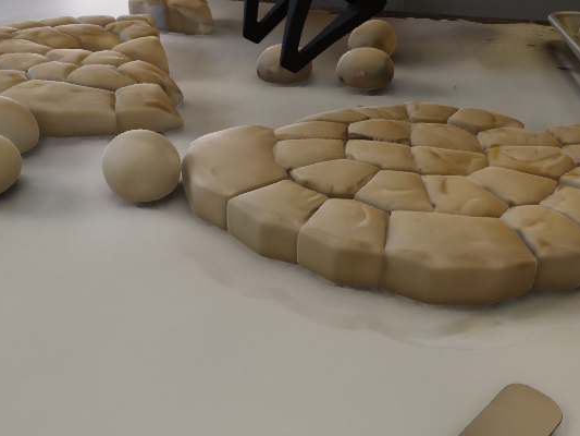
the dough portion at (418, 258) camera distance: 13.8 inches.
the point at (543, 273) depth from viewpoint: 14.3 inches.
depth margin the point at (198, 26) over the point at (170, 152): 13.5 inches.
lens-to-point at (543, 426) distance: 11.2 inches.
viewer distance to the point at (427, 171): 17.0 inches.
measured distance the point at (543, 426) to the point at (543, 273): 4.0 inches.
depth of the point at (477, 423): 11.2 inches.
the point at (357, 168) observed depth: 16.6 inches.
